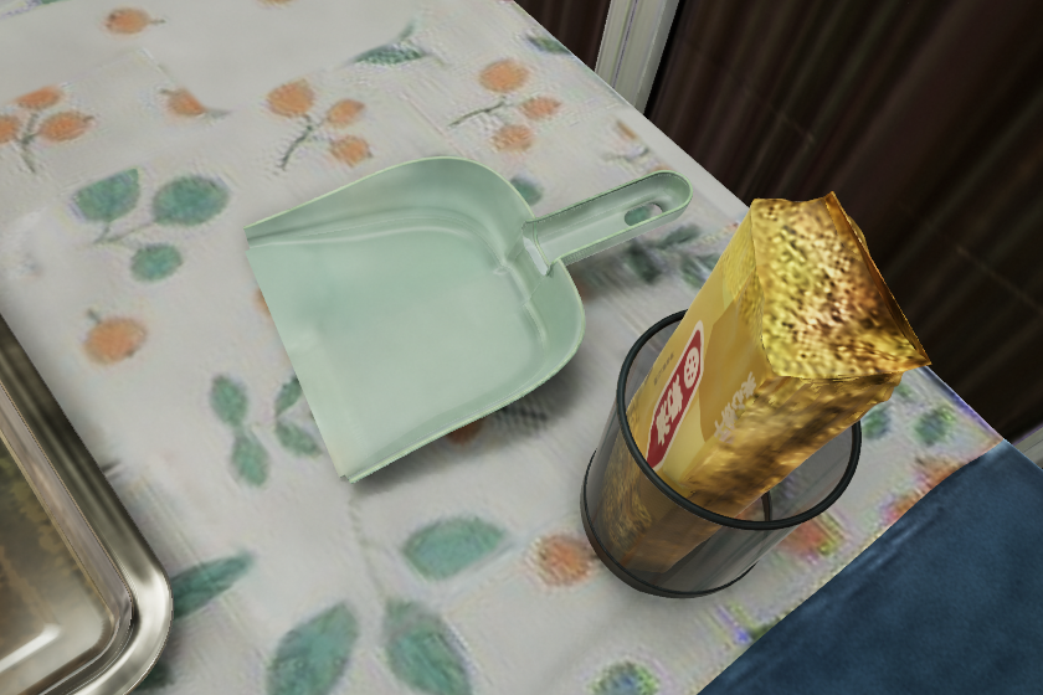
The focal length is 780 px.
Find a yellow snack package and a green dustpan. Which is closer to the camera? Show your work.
Yellow snack package: pixel (744, 348), depth: about 19.5 cm
Green dustpan: pixel (445, 318), depth: about 36.2 cm
Comparison: 19.5 < 36.2
Answer: yellow snack package
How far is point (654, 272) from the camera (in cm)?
39.9
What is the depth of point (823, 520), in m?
0.338
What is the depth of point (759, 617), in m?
0.308
